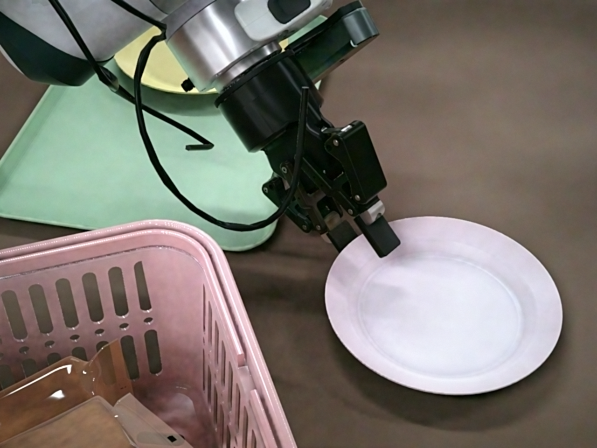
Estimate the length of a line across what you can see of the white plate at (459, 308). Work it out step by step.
Real size ≈ 18.4 cm
Opposite edges: (325, 286), (561, 325)
Apparent size = √((561 - 325)² + (325 - 286)²) = 239 px
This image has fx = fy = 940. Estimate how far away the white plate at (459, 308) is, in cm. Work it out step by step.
Distance from the camera = focal length × real size / apparent size = 940 × 18.4 / 239 = 72.4 cm
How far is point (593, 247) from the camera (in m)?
0.810
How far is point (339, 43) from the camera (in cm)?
76.5
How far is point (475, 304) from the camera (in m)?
0.755
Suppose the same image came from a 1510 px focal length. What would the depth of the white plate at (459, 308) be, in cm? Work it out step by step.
Distance from the camera = focal length × real size / apparent size = 1510 × 18.4 / 239 = 116.3 cm
